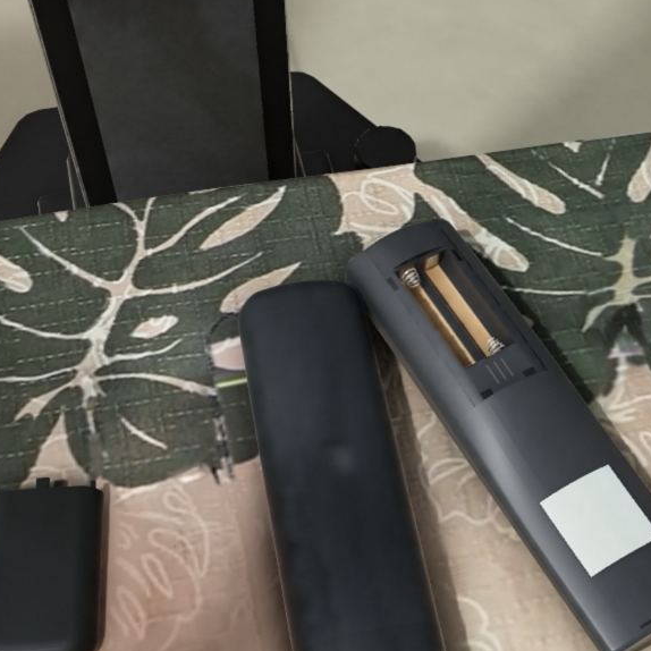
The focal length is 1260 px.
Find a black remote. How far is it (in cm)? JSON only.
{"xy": [608, 564], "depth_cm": 41.0}
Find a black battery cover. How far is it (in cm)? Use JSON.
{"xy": [39, 551], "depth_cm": 40.9}
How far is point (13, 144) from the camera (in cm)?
112.1
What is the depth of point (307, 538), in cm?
40.4
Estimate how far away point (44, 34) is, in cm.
72.5
